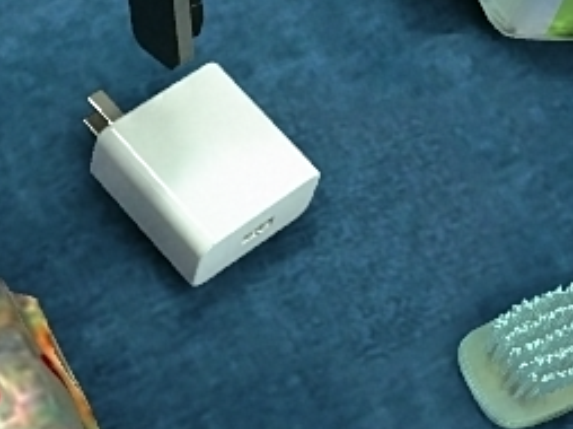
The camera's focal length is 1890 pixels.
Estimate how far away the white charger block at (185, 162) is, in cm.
58.4
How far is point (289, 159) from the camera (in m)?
0.581
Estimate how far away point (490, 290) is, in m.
0.597
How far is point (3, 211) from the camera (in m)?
0.586
